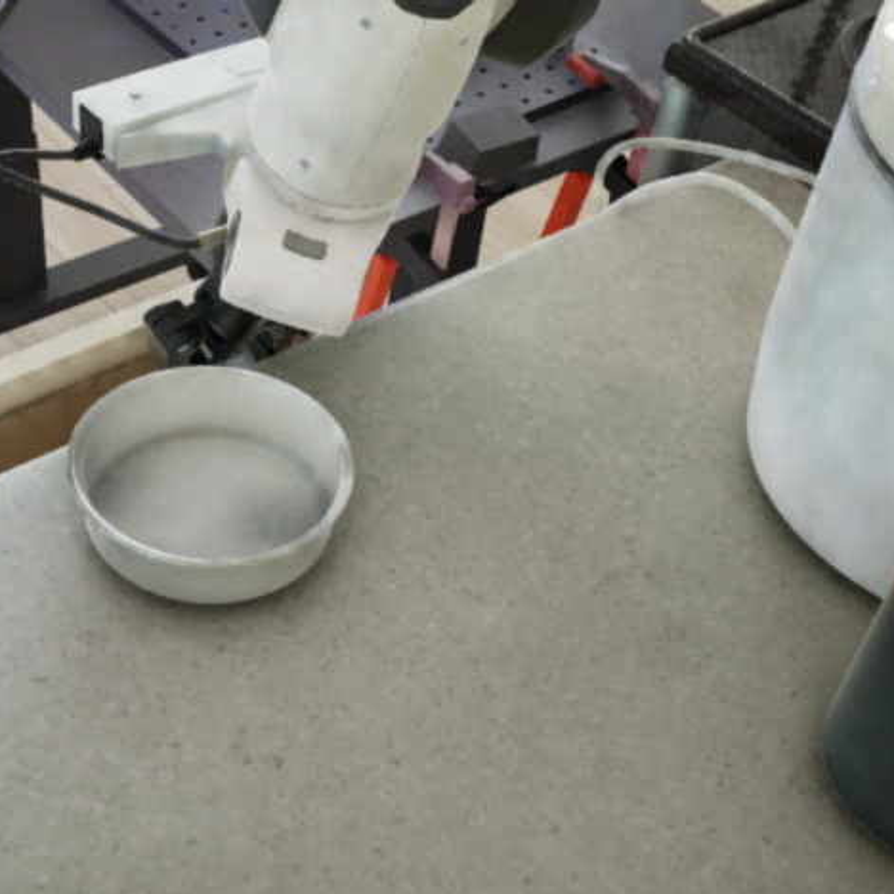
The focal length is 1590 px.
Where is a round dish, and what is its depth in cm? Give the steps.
Location: (272, 465)
Edge pixels: (69, 485), (351, 485)
Size in pixels = 351 − 69 = 282 px
Real size ≈ 13.3 cm
Distance = focal length × real size / size in pixels = 1590 × 13.3 / 282 = 75.0 cm
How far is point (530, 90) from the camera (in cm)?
126.3
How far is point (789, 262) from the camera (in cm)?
78.7
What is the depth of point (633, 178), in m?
1.284
